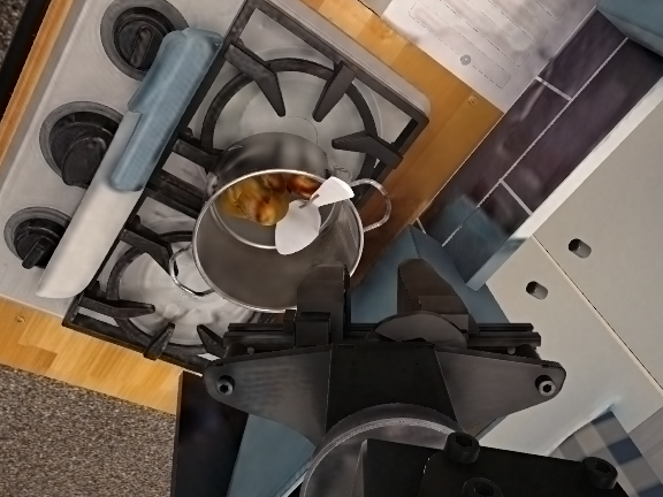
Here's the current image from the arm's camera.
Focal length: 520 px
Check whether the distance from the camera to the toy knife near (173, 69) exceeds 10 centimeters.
yes

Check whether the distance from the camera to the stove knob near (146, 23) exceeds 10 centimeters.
yes

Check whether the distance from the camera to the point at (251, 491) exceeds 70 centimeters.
no

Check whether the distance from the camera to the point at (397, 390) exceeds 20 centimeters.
no

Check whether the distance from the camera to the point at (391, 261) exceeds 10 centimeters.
yes

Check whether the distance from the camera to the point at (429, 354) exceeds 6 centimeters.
yes

